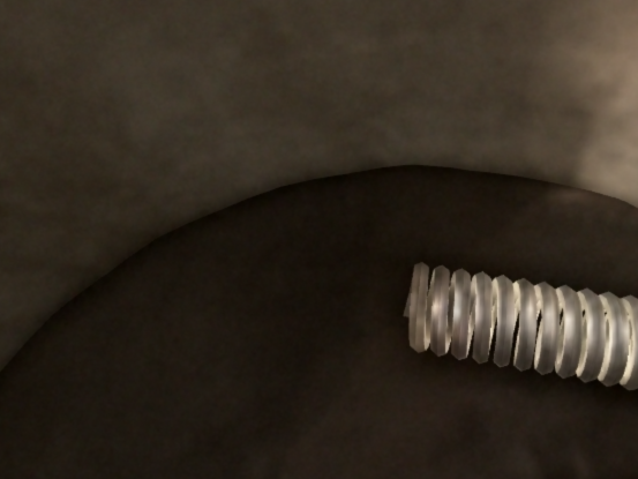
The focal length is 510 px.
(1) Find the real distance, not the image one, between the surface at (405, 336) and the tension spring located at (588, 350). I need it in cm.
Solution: 2.9 cm.
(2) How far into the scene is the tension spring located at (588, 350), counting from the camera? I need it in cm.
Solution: 6.1 cm.
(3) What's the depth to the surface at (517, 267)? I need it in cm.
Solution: 7.8 cm.
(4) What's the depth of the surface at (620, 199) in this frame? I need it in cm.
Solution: 7.4 cm.
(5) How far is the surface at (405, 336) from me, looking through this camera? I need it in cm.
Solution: 8.1 cm.
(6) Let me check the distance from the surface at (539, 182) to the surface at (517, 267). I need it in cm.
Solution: 1.4 cm.
